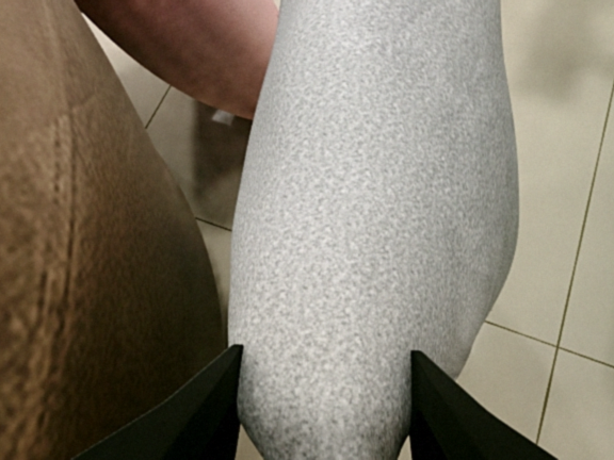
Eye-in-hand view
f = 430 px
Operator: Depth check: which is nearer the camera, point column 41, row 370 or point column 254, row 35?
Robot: point column 41, row 370
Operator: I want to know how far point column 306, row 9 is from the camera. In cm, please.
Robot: 15.2
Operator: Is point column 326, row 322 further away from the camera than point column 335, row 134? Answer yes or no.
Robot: No.
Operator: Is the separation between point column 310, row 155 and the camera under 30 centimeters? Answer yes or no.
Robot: Yes.
